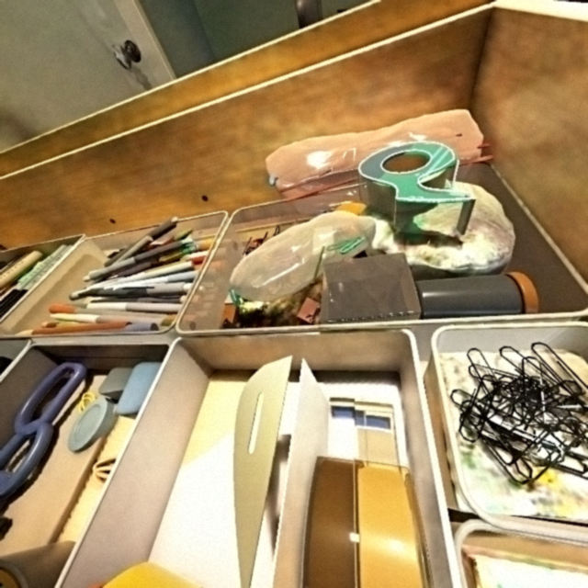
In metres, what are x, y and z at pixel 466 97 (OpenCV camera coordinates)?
(0.147, -0.168, 0.205)

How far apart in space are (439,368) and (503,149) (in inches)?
6.58

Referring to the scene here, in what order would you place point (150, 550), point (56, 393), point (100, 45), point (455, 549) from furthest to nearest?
point (100, 45), point (56, 393), point (150, 550), point (455, 549)

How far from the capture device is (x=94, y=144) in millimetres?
277

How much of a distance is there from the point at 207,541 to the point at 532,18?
0.339 metres

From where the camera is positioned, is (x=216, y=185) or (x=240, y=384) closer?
(x=240, y=384)

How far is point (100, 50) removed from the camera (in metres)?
0.761

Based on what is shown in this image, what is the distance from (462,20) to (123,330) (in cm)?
34.1

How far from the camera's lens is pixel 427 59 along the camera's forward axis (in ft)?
0.623

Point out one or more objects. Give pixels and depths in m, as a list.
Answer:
- yellow brown case (382, 511): 0.077 m
- beige marker (27, 264): 0.355 m

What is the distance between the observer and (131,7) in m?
0.821

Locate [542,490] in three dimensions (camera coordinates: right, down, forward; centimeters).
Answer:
(9.1, 7.2, 8.8)

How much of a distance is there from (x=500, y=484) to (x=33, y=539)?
26.2 centimetres

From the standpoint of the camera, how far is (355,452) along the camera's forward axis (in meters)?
0.138

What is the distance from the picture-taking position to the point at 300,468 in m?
0.090

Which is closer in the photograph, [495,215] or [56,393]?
[495,215]

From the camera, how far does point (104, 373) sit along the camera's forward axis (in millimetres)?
221

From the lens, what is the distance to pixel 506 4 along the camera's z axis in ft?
0.512
